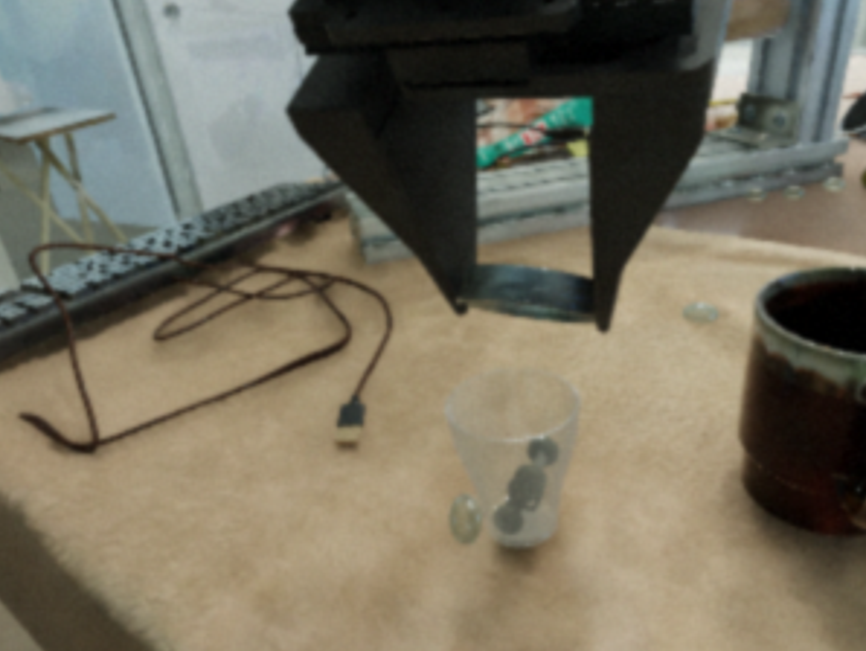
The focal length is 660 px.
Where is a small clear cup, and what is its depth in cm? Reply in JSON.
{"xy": [507, 469], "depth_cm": 23.7}
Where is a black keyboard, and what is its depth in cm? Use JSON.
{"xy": [36, 318], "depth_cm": 46.8}
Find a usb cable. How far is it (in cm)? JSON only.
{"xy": [344, 431], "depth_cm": 34.6}
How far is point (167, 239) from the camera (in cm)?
58.8
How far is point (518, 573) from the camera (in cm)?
25.9
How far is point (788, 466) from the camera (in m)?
0.250
